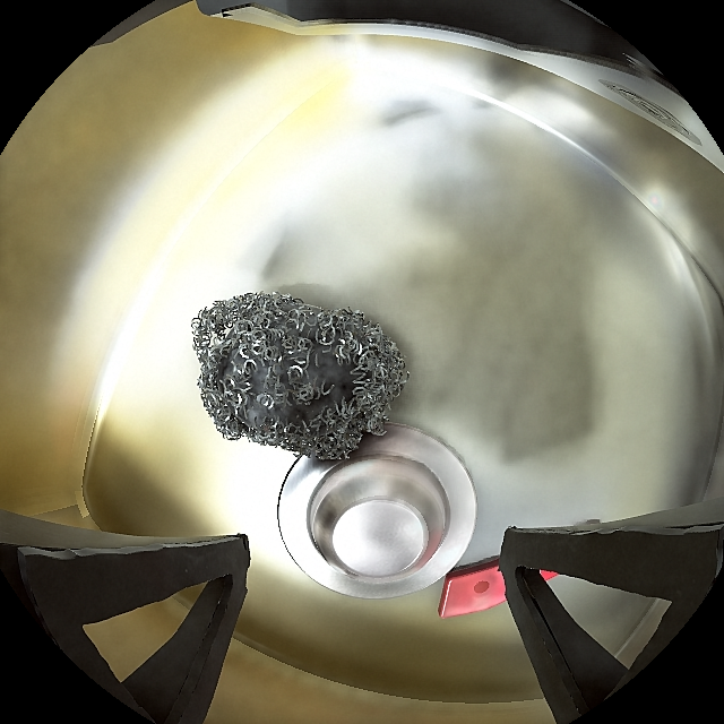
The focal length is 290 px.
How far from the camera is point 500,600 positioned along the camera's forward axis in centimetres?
9.4

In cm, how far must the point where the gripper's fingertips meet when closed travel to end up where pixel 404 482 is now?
3.6

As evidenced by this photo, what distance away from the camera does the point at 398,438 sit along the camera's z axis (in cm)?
11.1

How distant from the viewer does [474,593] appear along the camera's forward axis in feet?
0.313

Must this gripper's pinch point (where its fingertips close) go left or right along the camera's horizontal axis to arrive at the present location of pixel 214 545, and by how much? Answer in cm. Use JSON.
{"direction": "left", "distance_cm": 3.6}

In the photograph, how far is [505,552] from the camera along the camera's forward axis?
6.1cm

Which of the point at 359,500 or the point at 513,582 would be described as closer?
the point at 513,582

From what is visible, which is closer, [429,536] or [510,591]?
[510,591]

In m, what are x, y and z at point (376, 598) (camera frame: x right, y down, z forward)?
(0.006, 0.109, 0.100)

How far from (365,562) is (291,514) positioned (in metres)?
0.038

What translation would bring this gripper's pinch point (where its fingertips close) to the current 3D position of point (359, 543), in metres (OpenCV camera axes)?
(-0.005, 0.010, 0.023)

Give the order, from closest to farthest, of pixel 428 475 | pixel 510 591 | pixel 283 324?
1. pixel 510 591
2. pixel 283 324
3. pixel 428 475

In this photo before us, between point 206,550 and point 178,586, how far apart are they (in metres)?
0.013

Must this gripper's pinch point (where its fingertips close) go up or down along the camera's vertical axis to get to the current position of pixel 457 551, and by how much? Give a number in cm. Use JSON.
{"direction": "down", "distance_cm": 2.8}

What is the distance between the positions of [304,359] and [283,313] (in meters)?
0.018

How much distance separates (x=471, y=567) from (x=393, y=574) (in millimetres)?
44

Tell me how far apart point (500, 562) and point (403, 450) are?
0.058m

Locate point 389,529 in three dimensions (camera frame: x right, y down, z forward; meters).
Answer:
(0.010, 0.059, 0.089)

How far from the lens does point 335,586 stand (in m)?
0.102

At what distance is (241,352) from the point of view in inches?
3.09

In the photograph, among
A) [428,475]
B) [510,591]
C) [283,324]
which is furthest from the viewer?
[428,475]

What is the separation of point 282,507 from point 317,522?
2.0cm

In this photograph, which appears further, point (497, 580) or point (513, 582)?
point (497, 580)

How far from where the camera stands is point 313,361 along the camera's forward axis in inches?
3.33

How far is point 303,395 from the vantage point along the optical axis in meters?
0.082

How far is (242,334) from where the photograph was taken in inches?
3.27

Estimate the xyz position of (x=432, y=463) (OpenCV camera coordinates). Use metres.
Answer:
(0.029, 0.041, 0.109)
